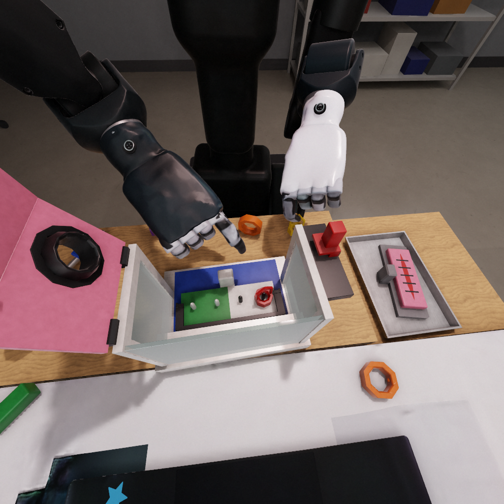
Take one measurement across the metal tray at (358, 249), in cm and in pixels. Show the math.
True span ≈ 19.0 cm
Opposite edges: (382, 233), (423, 333)
Apparent span = √((423 − 382)² + (333 − 233)²) = 108 px
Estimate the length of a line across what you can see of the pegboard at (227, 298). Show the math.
True span ≈ 7.0 cm
Opposite edges: (223, 269), (230, 318)
Apparent span = √((230 − 223)² + (318 − 269)²) = 49 px
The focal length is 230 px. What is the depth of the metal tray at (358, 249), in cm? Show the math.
Depth = focal length × true span ÷ apparent span = 230 × 19.0 ÷ 108 = 40.5 cm
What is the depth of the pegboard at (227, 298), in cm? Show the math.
Depth = focal length × true span ÷ apparent span = 230 × 7.0 ÷ 49 = 32.9 cm
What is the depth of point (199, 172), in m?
0.644
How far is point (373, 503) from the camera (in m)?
0.230
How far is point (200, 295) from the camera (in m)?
0.337
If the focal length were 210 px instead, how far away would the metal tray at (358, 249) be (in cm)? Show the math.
Depth = focal length × true span ÷ apparent span = 210 × 19.0 ÷ 108 = 36.9 cm
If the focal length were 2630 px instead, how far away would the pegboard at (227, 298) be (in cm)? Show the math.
Depth = focal length × true span ÷ apparent span = 2630 × 7.0 ÷ 49 = 375.7 cm
